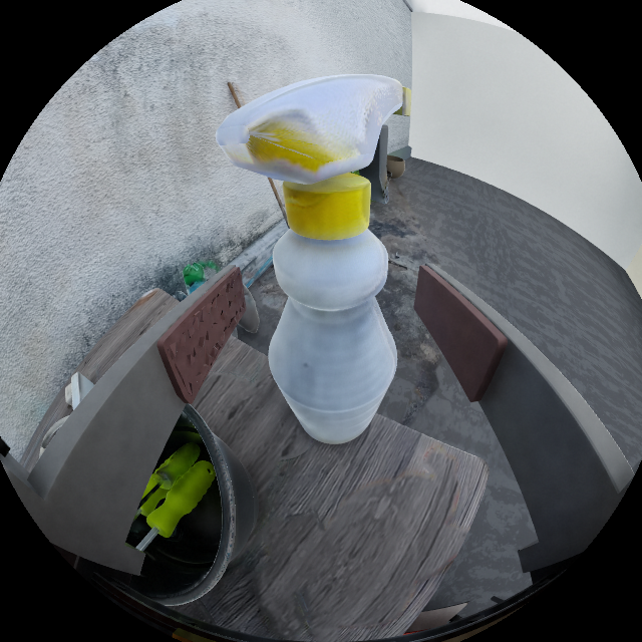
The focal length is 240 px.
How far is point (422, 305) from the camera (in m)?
0.086
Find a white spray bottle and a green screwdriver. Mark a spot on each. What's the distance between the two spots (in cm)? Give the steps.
White spray bottle: pixel (315, 339), depth: about 10.2 cm
Green screwdriver: pixel (159, 524), depth: about 10.4 cm
Gap across the image: about 18.6 cm
Depth gap = 10.4 - 10.2 = 0.2 cm
Distance = sqrt(gap across the image^2 + depth gap^2) = sqrt(18.6^2 + 0.2^2) = 18.6 cm
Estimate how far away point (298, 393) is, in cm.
12.2
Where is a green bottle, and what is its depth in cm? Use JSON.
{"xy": [190, 280], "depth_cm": 85.3}
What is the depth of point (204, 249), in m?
1.044
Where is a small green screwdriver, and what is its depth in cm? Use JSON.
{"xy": [191, 455], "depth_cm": 18.2}
